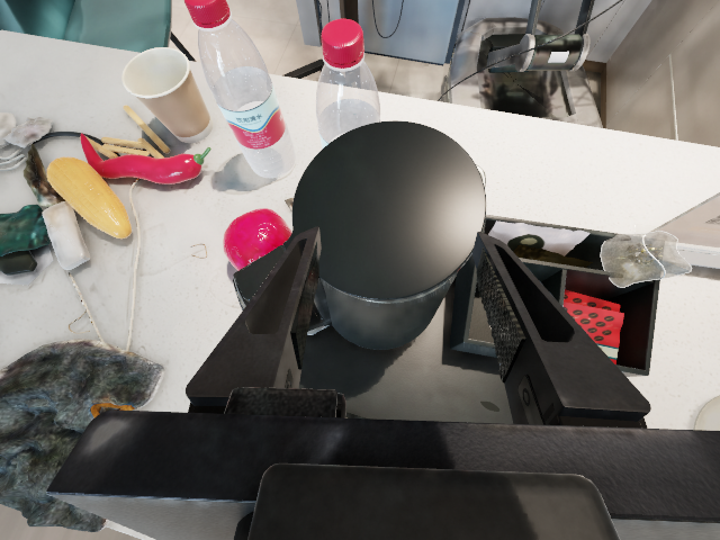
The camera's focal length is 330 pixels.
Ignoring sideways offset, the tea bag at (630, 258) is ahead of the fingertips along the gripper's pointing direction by 13.0 centimeters.
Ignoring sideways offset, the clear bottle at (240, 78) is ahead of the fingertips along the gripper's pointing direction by 24.2 centimeters.
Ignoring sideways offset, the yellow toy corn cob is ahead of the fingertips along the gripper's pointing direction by 24.1 centimeters.
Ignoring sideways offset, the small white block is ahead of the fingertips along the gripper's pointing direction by 19.5 centimeters.
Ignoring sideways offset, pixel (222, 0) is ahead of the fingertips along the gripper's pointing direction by 23.6 centimeters.
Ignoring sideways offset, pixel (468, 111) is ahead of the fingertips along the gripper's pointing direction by 40.8 centimeters.
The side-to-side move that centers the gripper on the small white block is 36.9 centimeters to the left.
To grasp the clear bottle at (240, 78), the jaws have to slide left.
